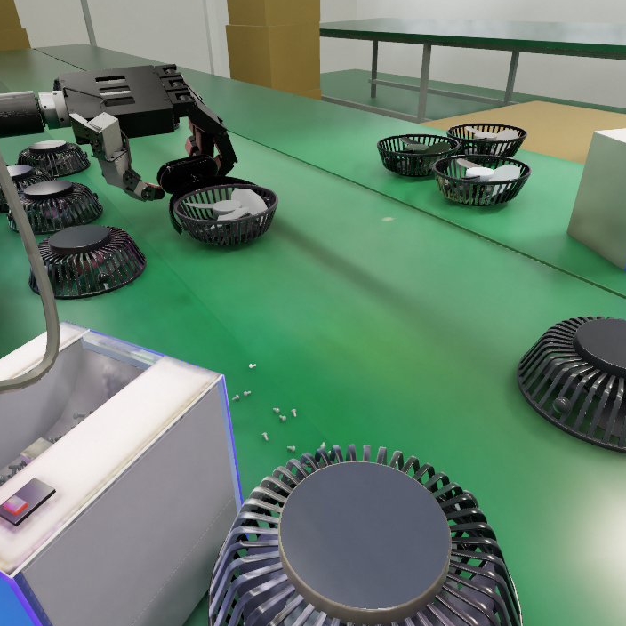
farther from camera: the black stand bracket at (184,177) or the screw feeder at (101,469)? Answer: the black stand bracket
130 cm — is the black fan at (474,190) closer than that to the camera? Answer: yes
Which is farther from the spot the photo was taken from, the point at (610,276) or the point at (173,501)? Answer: the point at (610,276)
